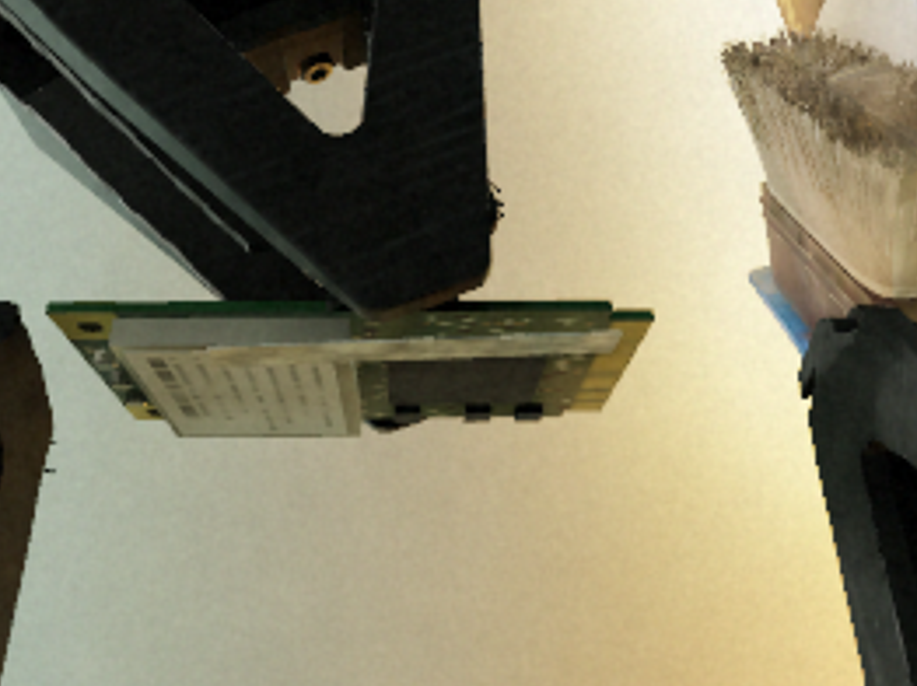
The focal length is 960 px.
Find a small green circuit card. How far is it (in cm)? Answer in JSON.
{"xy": [327, 379], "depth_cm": 8.7}
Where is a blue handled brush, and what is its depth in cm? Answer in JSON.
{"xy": [869, 215], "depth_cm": 18.8}
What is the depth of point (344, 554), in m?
0.385
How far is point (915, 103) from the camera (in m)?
0.196
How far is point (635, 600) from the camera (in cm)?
35.8
